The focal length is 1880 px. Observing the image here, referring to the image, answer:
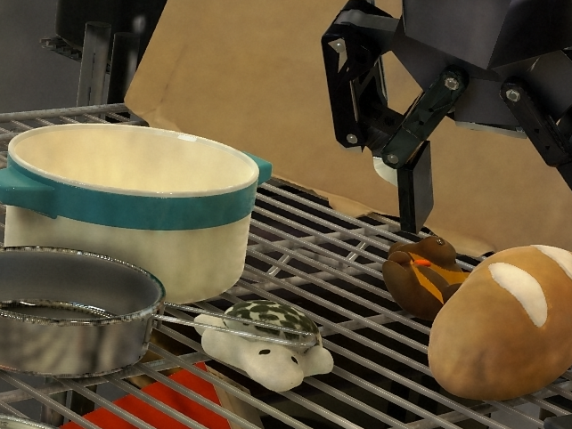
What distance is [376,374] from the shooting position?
1.81 meters

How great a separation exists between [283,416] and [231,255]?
0.464 ft

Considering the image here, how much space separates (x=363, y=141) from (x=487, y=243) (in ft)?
0.92

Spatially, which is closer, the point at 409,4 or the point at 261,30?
the point at 409,4

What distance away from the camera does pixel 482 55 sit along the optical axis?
27.65 inches

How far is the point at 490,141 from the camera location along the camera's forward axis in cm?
108.9

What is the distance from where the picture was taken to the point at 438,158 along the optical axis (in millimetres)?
1110

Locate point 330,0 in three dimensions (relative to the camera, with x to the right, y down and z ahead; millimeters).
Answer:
(28, -135, 1182)

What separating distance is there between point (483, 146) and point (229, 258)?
23.5 cm

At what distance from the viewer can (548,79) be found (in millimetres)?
733

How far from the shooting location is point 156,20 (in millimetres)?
1622

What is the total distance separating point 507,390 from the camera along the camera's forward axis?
0.82m

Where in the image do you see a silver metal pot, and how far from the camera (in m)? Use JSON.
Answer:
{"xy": [6, 303], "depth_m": 0.871}

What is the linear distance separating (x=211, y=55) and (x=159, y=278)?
1.161 feet

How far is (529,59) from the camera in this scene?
0.73 metres

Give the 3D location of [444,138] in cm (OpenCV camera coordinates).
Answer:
(9.4, -4.5, 111.3)

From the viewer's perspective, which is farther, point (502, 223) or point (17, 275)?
point (502, 223)

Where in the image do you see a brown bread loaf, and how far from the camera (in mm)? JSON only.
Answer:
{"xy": [473, 337], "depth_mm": 818}

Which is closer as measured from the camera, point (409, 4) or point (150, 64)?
point (409, 4)
